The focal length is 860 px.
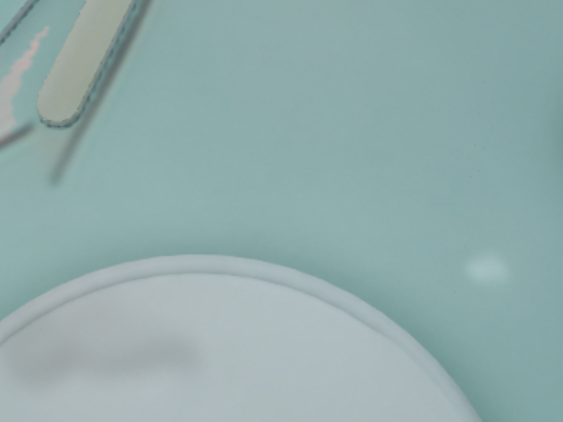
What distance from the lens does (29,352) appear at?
0.390 feet

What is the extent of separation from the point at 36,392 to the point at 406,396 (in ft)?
0.17

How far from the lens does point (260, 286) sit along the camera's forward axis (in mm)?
124

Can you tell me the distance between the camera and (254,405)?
0.387 ft

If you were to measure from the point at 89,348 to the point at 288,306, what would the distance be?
29mm

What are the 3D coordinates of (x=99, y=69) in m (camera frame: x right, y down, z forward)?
(-0.036, -0.028, 0.168)

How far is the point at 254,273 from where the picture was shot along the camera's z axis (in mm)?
124

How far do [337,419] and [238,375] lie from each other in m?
0.01

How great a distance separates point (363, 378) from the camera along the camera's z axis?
120 millimetres

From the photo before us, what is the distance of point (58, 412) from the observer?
0.381ft

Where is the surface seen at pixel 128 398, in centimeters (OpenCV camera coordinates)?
(-2.1, 2.6, 11.7)

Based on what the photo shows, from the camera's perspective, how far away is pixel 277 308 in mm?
123

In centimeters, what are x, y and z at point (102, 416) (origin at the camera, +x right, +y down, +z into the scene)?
(-2.4, 2.8, 11.6)

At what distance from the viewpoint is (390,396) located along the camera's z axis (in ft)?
0.39

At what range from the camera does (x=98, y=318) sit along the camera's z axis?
0.12 m

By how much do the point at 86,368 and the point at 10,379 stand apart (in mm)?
10

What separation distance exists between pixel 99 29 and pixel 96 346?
0.08 meters

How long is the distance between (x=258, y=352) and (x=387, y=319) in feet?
0.06
